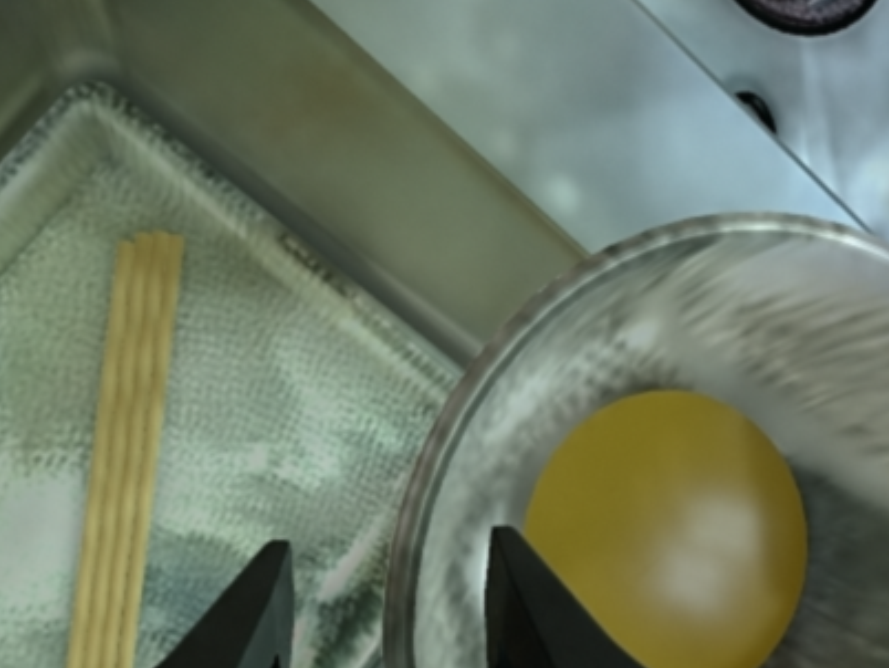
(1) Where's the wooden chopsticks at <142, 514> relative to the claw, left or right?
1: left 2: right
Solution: 1
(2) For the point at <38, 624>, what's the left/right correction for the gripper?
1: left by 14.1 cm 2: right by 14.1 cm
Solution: 1
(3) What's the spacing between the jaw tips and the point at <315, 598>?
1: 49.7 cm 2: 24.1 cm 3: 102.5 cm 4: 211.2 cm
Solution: 2
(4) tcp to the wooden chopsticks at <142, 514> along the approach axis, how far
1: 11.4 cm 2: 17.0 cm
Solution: 2
